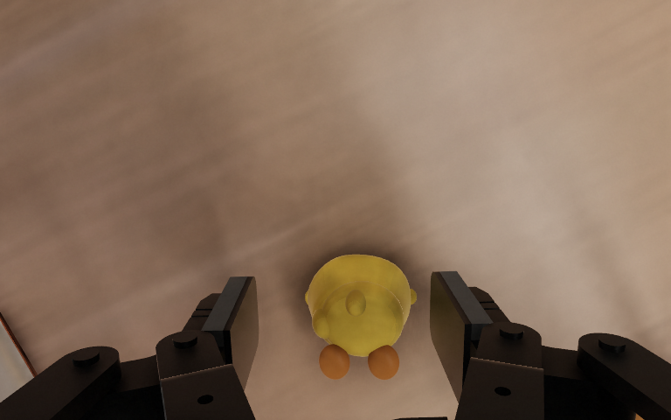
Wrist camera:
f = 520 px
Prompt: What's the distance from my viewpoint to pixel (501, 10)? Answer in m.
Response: 0.173 m

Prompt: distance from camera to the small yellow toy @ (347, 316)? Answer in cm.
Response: 15.1 cm

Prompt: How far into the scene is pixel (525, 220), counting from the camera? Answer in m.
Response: 0.179 m

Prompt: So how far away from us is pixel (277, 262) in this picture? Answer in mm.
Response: 182 mm

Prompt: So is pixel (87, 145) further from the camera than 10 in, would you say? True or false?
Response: False

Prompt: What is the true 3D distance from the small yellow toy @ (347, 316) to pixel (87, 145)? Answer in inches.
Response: 4.2 in

